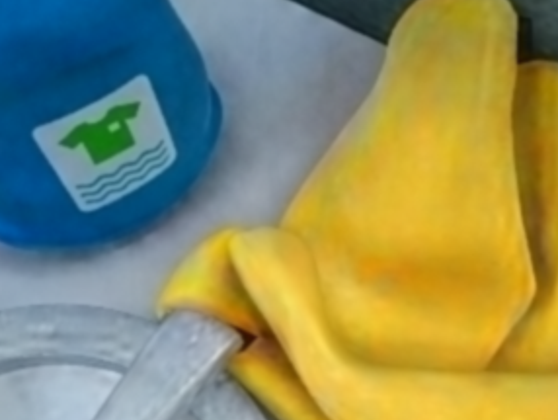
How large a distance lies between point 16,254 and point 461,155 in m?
0.13

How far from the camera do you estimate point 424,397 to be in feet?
0.65

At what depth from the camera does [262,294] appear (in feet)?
0.71

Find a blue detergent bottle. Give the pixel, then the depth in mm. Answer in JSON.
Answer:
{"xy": [53, 143], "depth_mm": 203}

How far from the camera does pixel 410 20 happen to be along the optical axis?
0.775 ft

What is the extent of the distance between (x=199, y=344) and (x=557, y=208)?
91 millimetres

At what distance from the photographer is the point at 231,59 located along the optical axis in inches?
11.03

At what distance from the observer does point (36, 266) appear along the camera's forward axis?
0.840 ft

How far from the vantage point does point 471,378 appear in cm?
20.0

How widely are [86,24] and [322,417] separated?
102 millimetres

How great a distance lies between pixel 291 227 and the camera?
0.776 ft

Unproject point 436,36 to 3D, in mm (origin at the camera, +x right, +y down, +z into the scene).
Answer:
(38, -42, 224)

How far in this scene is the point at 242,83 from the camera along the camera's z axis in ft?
0.91

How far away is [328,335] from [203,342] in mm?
30

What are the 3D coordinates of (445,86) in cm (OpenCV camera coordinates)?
(4.0, -2.9, 21.8)
